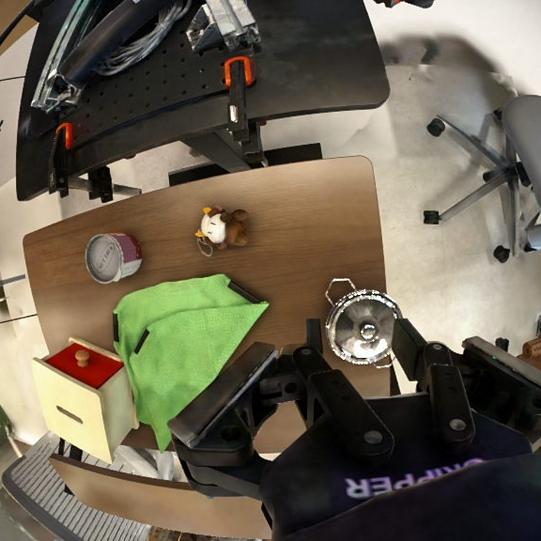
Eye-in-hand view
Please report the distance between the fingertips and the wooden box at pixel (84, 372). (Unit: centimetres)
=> Something like 40.3 cm.
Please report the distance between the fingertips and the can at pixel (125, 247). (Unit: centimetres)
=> Something like 31.1 cm.
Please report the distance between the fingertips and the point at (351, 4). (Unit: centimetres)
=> Something like 40.6 cm.
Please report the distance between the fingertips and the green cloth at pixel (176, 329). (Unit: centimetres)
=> Something like 30.3 cm.
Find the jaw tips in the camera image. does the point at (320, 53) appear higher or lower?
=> In the camera image, the point at (320, 53) appears higher than the jaw tips.
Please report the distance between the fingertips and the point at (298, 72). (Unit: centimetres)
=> Something like 29.6 cm.
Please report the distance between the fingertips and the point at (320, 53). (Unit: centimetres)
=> Something like 32.0 cm.
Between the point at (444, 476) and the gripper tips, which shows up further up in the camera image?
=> In the camera image, the gripper tips appear further up.
